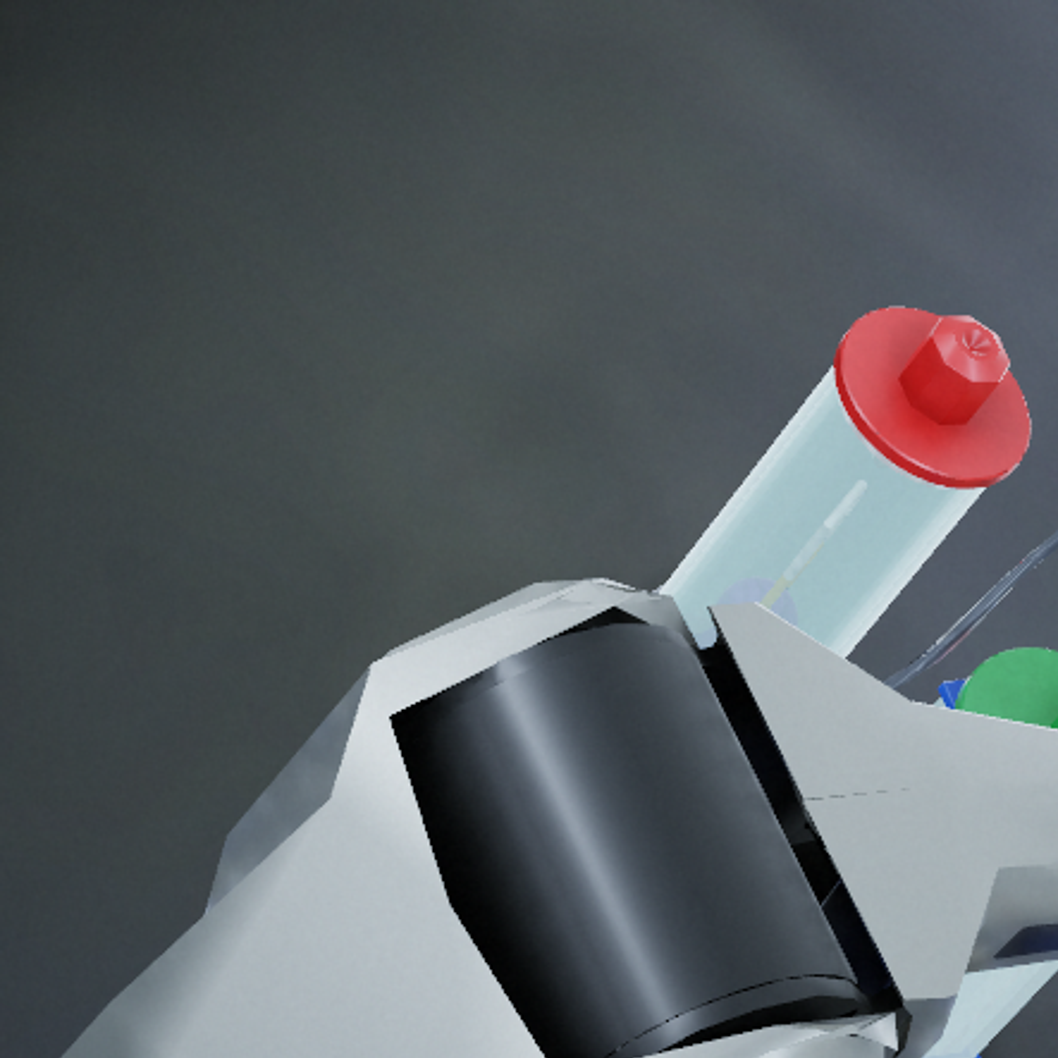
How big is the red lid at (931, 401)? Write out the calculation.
True size ≈ 4.3 cm
Edge pixels: (921, 477), (943, 317)
Size in the image = √((943 − 921)² + (477 − 317)²) = 162 px
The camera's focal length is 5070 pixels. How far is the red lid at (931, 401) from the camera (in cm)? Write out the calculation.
Distance = focal length × true size / size in the image = 5070 × 4.3 / 162 = 134.6 cm
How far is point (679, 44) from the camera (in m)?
1.626
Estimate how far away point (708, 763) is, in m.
0.839
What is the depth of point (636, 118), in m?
1.595
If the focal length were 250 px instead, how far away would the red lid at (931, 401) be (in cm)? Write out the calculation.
Distance = focal length × true size / size in the image = 250 × 4.3 / 162 = 6.6 cm
